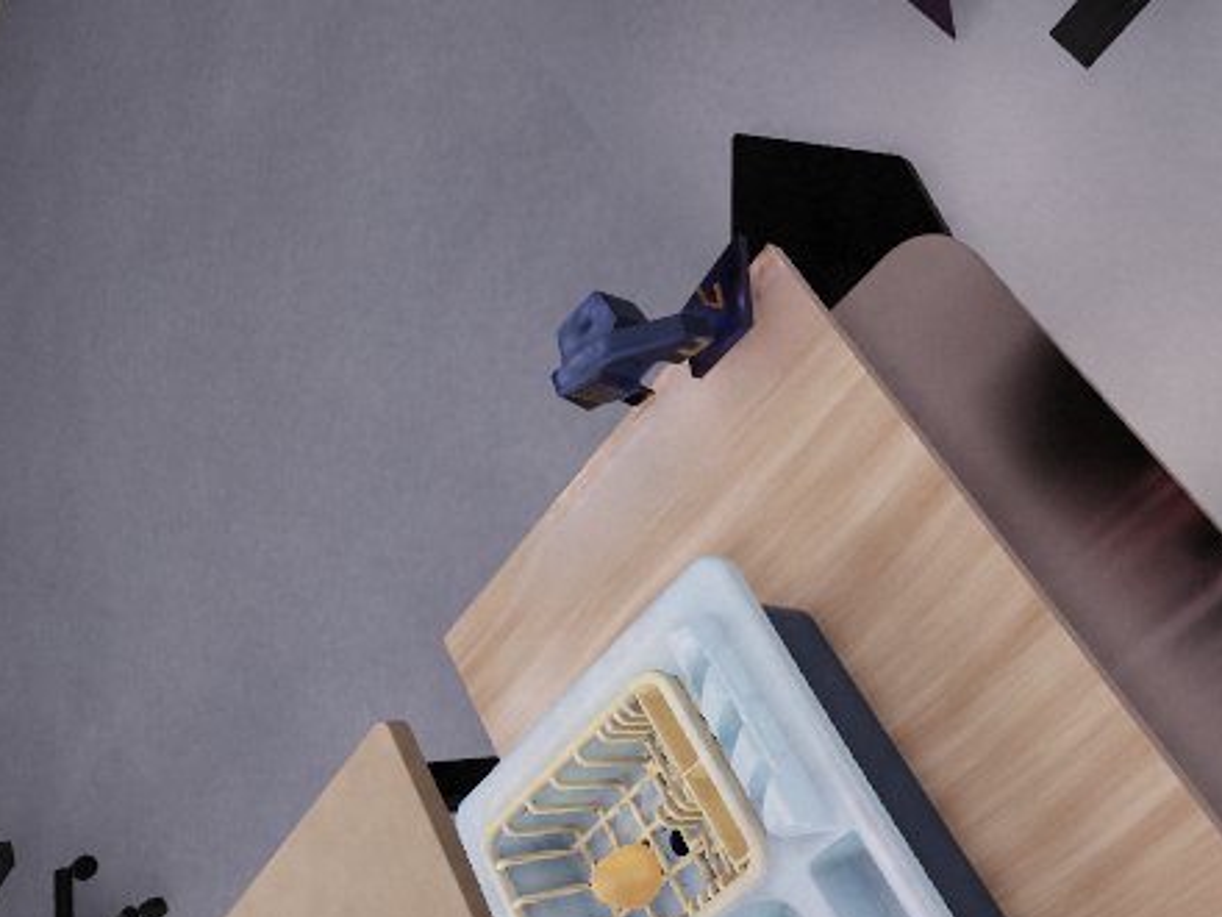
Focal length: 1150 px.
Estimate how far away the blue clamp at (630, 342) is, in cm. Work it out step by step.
Physical span ≈ 13.0 cm
Edges: (552, 373), (752, 295)
Span in the image = sqrt((752 - 552)^2 + (373 - 295)^2) = 215 px
Depth = focal length * physical span / span in the image = 1150 * 13.0 / 215 = 69.5 cm
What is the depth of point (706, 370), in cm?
72.3
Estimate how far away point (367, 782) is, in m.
0.97
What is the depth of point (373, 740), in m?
0.96
